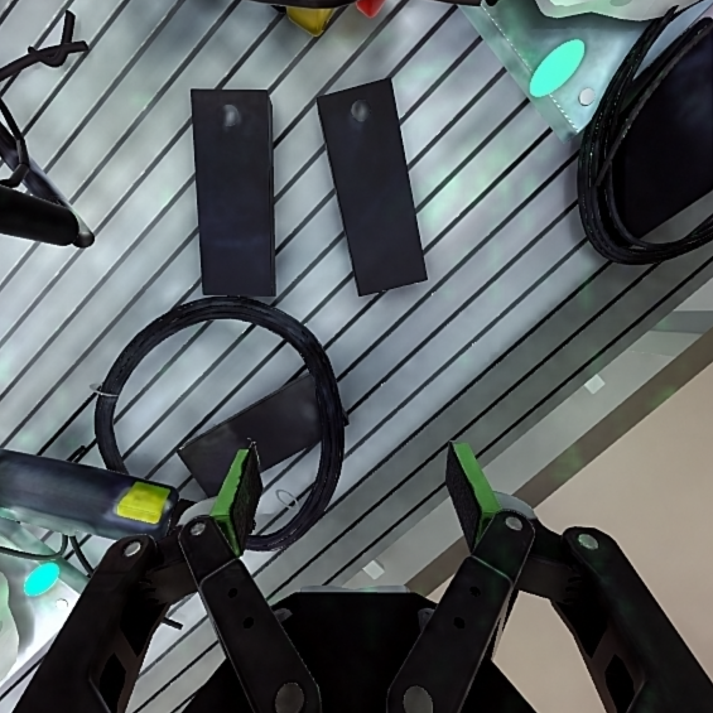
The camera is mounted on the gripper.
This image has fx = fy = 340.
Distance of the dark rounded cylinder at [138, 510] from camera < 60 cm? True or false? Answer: True.
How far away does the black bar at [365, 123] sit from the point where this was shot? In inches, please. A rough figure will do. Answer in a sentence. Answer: The black bar at [365, 123] lies at roughly 10 in from the camera.
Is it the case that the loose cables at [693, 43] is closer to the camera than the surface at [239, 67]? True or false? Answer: True.
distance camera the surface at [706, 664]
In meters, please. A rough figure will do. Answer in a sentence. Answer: The distance between the lens and the surface at [706, 664] is 0.19 m.
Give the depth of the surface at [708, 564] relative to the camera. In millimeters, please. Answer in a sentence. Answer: In camera coordinates, the surface at [708, 564] has a depth of 181 mm.
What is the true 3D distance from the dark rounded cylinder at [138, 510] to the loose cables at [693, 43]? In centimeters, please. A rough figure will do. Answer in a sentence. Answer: distance from the dark rounded cylinder at [138, 510] to the loose cables at [693, 43] is roughly 50 cm
